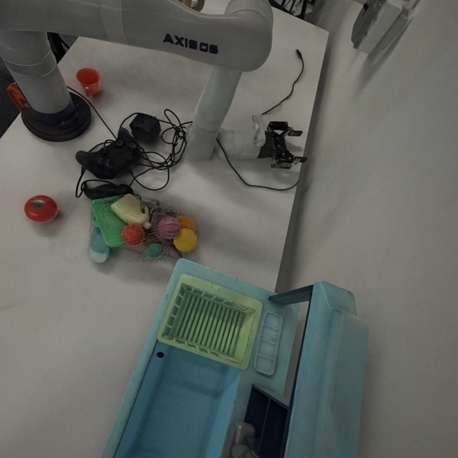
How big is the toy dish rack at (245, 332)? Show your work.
Actual span: about 18.0 cm
Edges: (168, 306), (255, 335)
Span in pixels = sqrt((255 - 168)^2 + (335 - 306)^2) = 92 px
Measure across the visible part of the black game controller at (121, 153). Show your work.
Actual span: about 13.3 cm
Edges: (100, 179), (134, 138)
Span in pixels = sqrt((134 - 100)^2 + (179 - 138)^2) = 53 px
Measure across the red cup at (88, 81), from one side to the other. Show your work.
Actual span: about 5.8 cm
Edges: (81, 86), (99, 75)
Span in pixels = sqrt((99 - 81)^2 + (86 - 75)^2) = 21 px
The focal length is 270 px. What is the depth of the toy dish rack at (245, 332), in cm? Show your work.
Depth = focal length * actual span / span in pixels = 270 * 18.0 / 92 = 52.8 cm
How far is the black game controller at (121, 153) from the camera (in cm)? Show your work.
Depth = focal length * actual span / span in pixels = 270 * 13.3 / 53 = 67.8 cm
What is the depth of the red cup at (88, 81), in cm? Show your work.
Depth = focal length * actual span / span in pixels = 270 * 5.8 / 21 = 74.6 cm
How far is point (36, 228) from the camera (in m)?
0.617
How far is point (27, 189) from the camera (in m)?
0.641
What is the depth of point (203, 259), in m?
0.677
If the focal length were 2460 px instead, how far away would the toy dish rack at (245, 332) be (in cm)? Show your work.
Depth = focal length * actual span / span in pixels = 2460 * 18.0 / 92 = 481.3 cm
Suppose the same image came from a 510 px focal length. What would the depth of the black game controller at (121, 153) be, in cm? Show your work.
Depth = focal length * actual span / span in pixels = 510 * 13.3 / 53 = 128.0 cm
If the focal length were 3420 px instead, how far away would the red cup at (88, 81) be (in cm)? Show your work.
Depth = focal length * actual span / span in pixels = 3420 * 5.8 / 21 = 944.6 cm
